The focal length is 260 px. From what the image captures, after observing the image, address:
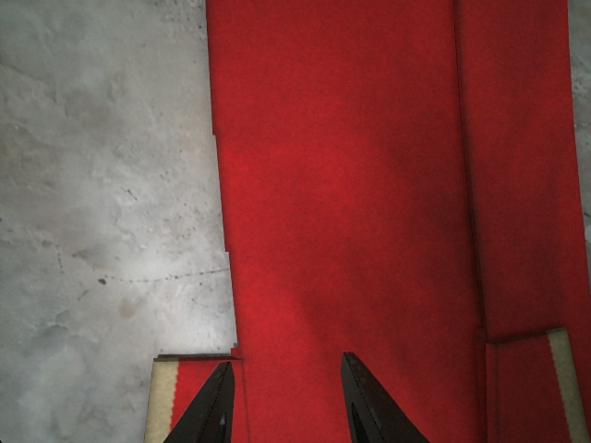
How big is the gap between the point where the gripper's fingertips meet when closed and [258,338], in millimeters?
70

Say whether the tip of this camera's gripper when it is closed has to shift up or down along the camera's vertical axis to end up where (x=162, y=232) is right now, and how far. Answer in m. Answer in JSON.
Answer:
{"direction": "up", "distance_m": 0.046}

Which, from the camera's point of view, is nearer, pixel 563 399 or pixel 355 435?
pixel 355 435

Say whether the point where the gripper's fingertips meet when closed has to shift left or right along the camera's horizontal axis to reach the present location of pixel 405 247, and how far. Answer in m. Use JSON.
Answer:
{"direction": "right", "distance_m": 0.074}

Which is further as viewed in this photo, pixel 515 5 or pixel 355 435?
pixel 515 5

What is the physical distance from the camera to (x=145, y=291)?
0.508 ft

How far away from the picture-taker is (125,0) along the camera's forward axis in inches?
6.01

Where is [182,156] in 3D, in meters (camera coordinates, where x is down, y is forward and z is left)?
(-0.039, 0.157, 0.069)

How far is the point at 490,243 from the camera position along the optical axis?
0.168 metres

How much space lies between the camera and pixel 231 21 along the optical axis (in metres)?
0.154

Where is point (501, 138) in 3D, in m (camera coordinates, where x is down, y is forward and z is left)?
(-0.054, 0.168, -0.134)

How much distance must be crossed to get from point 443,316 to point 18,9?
31.4 cm

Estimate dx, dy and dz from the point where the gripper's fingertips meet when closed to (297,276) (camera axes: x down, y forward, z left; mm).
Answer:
(-19, 67, -4)

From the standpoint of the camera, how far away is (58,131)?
0.490 feet

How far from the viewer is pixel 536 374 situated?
167mm

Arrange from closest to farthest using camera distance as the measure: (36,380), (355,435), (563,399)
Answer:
(355,435), (36,380), (563,399)

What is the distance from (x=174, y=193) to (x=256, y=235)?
0.183 ft

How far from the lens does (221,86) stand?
154mm

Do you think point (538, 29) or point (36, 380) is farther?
point (538, 29)

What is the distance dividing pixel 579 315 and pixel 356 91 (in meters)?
0.212

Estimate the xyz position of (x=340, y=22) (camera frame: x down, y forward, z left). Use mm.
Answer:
(-124, 161, -28)

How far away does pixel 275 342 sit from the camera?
0.518 feet

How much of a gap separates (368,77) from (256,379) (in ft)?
0.657

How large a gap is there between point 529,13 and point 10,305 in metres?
0.367

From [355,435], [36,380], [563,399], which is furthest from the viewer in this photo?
[563,399]

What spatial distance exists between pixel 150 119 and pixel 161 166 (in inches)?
1.13

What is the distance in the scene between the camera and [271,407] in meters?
0.158
